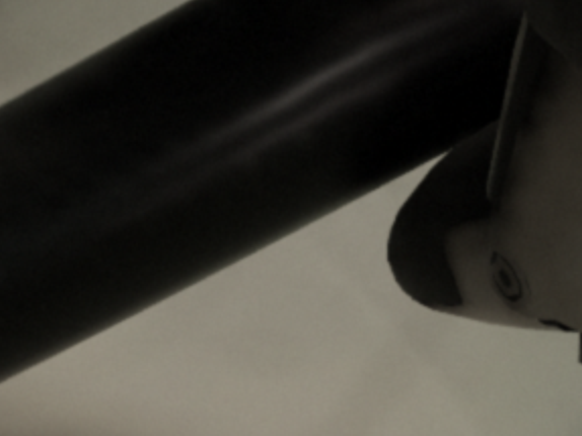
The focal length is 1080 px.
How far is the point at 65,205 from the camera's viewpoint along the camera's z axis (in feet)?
0.27

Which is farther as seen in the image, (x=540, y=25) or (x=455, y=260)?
(x=455, y=260)

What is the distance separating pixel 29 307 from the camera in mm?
85

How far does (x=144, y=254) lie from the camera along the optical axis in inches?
3.33

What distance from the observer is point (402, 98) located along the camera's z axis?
8.3 centimetres

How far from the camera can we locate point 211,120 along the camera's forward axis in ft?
0.27

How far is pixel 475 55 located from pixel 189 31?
2.2cm

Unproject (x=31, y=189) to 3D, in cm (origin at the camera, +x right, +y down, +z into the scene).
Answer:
(-2.0, -0.2, 8.2)

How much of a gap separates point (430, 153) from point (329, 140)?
10 mm

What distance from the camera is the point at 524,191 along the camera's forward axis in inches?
2.58

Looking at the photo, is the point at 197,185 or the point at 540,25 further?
the point at 197,185

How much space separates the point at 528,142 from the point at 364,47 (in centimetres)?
2.3

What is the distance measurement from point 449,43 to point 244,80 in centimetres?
1.6

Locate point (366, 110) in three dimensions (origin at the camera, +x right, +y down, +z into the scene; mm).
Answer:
(6, -8, 83)

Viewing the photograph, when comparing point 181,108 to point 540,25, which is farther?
point 181,108

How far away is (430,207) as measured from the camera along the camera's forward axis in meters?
0.08

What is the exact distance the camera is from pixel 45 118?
85 millimetres

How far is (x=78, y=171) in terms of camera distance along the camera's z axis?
0.270ft

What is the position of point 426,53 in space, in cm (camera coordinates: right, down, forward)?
(1.0, -1.2, 8.2)
